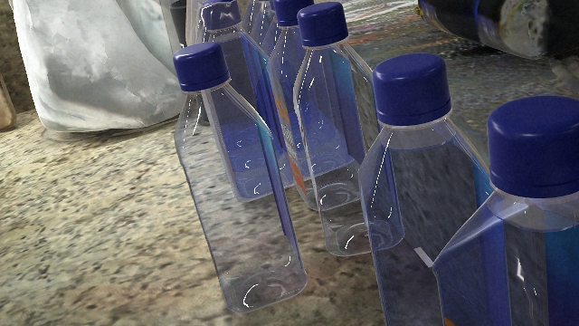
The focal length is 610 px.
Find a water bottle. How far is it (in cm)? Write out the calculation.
Position in the image: (222, 155)
Endpoints: (192, 45), (275, 303)
Span in pixels = √((275 − 192)² + (303 − 45)²) = 271 px
True span ≈ 17.9 cm
Distance = focal length × true span ÷ span in pixels = 610 × 17.9 ÷ 271 = 40.3 cm
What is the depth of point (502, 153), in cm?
18.7
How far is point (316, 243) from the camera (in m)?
0.49
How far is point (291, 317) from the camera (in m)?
0.41
